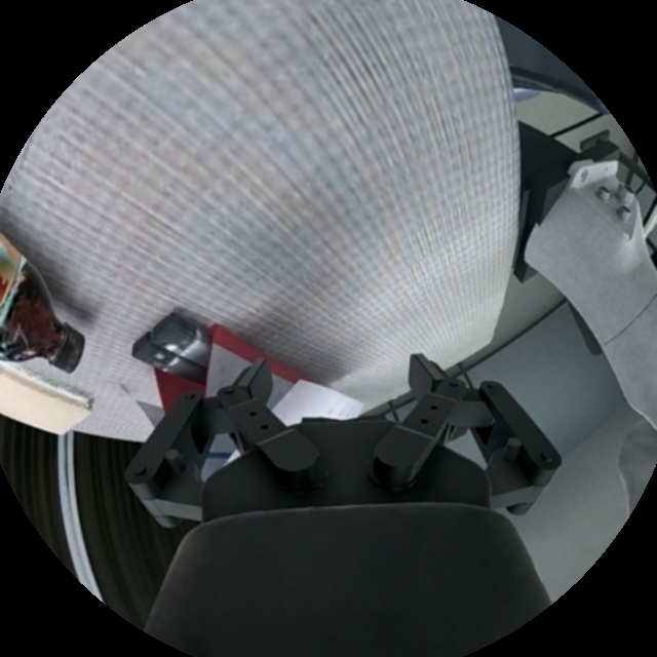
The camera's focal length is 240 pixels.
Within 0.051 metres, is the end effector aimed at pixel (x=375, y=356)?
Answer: no
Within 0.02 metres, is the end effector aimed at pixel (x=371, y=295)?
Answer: no
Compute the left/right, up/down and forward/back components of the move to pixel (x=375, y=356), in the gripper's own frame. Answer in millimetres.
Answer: 54 to the right, 64 down and 172 forward
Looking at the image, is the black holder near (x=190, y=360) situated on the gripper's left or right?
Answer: left
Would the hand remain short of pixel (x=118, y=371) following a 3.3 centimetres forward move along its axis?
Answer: no
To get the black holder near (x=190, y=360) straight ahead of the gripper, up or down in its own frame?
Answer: down
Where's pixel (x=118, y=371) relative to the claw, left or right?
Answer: left
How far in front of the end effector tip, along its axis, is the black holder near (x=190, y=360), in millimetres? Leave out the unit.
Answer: 27
